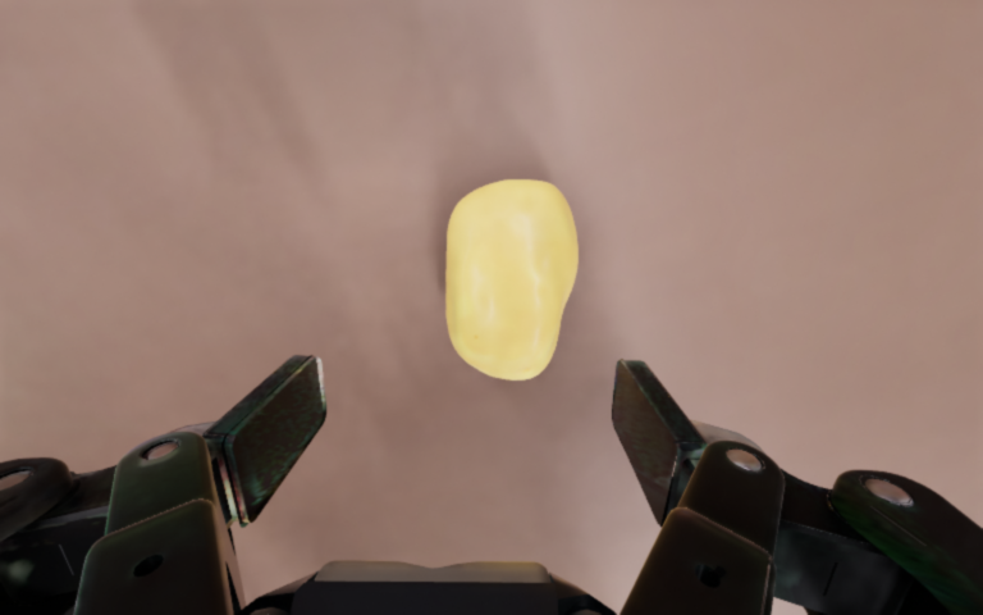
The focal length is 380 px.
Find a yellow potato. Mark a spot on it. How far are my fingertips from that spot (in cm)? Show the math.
Where the fingertips would meet: pixel (475, 370), depth ≈ 12.2 cm
Yellow potato: pixel (513, 262), depth ≈ 14.6 cm
Ahead = object depth - fingertip depth = 14.6 - 12.2 = 2.4 cm
Right of the fingertips ≈ 1.4 cm
Down from the fingertips ≈ -3.8 cm
Distance = √(ahead² + right² + down²) = √(2.4² + 1.4² + (-3.8)²) = 4.7 cm
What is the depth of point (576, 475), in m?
0.248
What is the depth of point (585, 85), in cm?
16.8
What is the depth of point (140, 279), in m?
0.204
